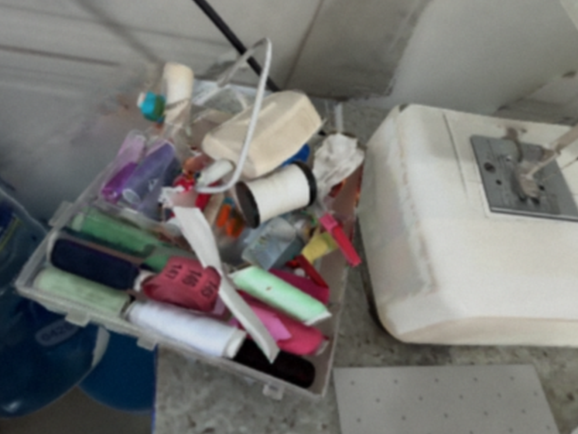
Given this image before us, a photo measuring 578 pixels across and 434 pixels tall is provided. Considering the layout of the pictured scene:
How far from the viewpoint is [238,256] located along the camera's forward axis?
8.96 inches

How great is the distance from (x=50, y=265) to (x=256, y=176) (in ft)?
0.409

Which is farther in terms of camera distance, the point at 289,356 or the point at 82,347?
the point at 82,347

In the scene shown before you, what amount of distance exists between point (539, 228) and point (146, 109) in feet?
0.874

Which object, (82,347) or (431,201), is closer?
(431,201)

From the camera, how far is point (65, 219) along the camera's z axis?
0.635ft

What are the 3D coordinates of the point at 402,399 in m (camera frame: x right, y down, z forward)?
(0.072, 0.121, 0.257)

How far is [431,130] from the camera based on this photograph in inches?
10.81

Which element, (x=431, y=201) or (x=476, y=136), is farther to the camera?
(x=476, y=136)

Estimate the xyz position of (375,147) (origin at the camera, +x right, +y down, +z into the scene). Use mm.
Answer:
(61, -51, 298)

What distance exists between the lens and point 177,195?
22.9cm

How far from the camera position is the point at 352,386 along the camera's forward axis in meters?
0.249

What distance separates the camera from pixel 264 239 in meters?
0.220

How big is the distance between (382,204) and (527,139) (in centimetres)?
11.6

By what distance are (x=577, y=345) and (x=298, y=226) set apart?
0.236 metres

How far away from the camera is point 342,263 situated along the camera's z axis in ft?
0.800

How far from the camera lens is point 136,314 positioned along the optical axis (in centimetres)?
18.7
